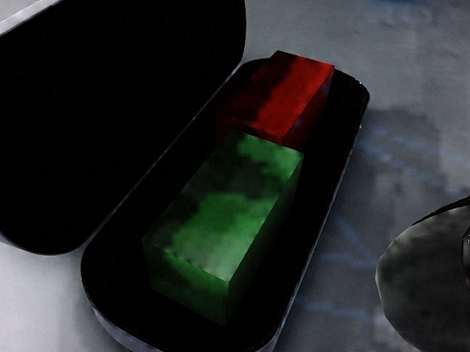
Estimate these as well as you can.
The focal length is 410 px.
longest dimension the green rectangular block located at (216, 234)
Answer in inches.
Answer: Roughly 2.5 inches.
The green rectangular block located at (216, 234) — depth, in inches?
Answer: Roughly 4.8 inches.
